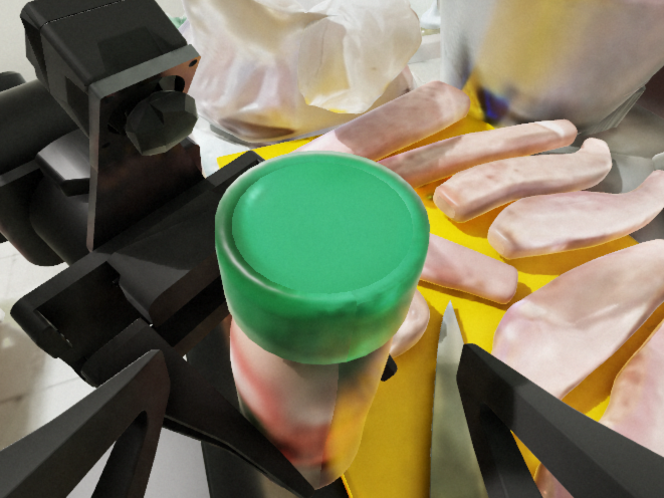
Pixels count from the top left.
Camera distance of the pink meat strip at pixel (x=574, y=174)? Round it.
I'd estimate 37 cm.
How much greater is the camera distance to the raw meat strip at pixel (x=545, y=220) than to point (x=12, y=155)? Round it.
By about 16 cm.
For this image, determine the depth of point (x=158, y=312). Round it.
The camera is 13 cm from point (x=158, y=312).
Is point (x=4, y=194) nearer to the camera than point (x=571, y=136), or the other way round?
It's point (x=4, y=194).
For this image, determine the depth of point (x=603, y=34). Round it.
Approximately 35 cm.
